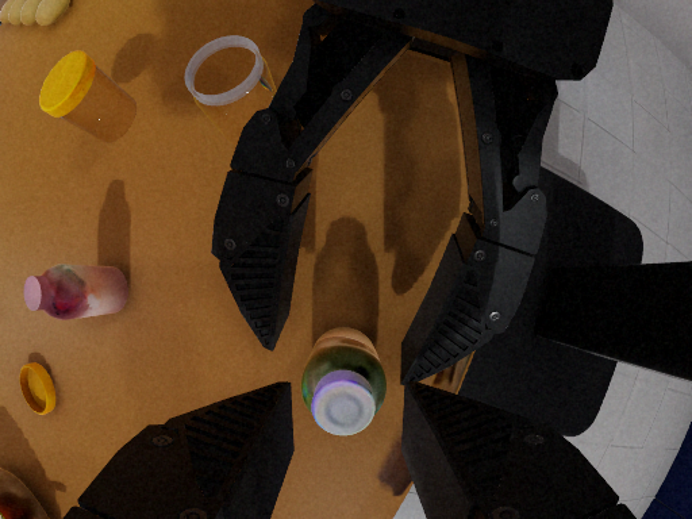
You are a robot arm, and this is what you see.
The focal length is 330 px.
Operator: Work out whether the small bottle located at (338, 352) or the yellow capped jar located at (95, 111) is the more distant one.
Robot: the yellow capped jar
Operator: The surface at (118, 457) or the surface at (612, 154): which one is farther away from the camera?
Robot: the surface at (612, 154)
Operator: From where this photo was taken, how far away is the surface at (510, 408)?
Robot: approx. 0.590 meters
